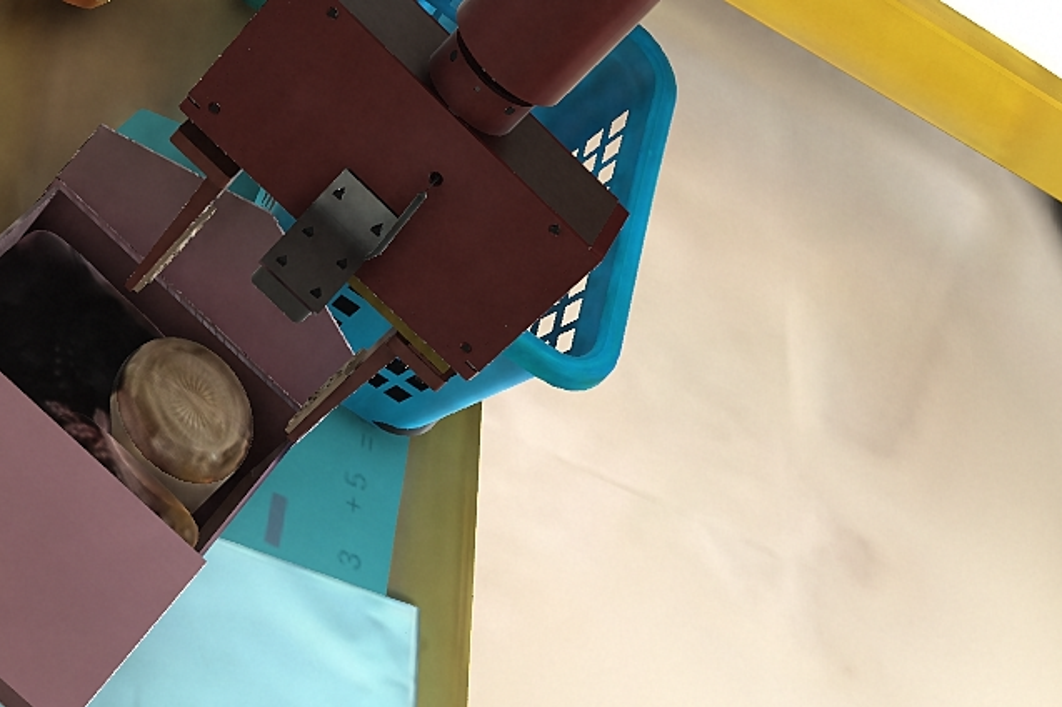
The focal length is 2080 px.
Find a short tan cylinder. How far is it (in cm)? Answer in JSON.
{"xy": [202, 401], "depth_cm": 83.9}
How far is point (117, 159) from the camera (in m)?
0.833
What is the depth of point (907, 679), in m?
2.306
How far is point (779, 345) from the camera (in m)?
2.451
